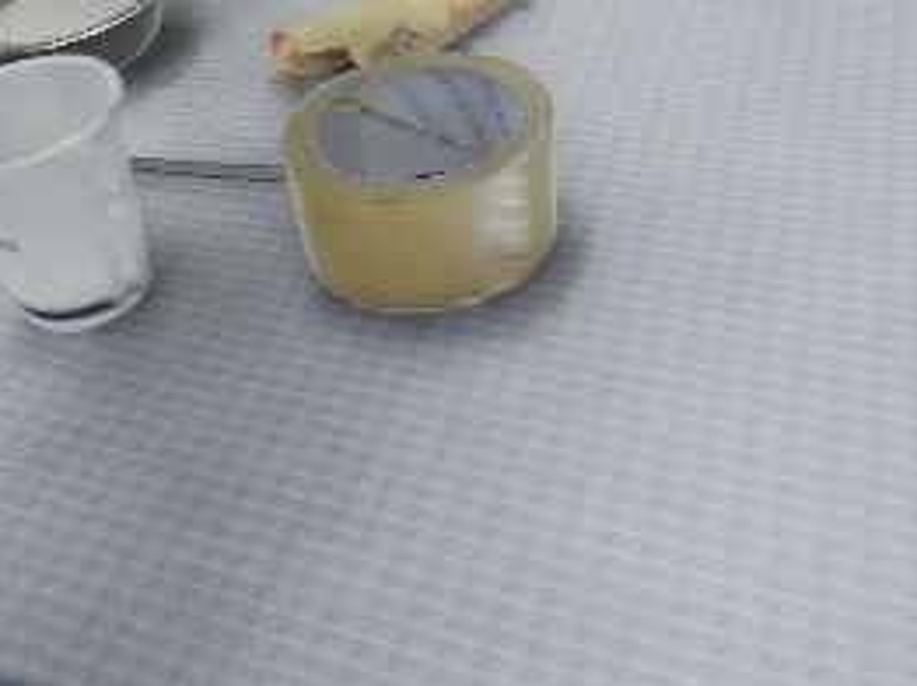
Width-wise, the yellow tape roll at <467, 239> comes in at 9.5 cm.
